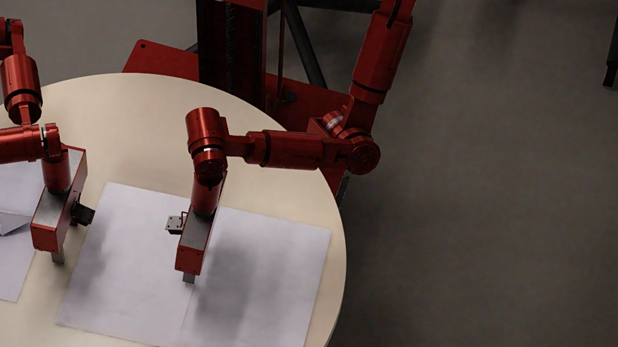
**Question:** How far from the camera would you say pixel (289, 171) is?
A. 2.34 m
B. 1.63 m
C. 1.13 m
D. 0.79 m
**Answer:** A.

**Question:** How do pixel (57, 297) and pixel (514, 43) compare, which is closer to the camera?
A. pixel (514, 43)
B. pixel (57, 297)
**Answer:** B.

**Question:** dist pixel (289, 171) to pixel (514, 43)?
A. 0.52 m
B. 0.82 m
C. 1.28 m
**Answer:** C.

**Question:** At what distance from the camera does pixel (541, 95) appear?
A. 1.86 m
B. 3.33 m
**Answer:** B.

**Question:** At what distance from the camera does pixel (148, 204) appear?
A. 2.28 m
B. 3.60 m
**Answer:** A.

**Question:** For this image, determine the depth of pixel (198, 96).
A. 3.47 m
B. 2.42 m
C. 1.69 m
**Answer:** B.

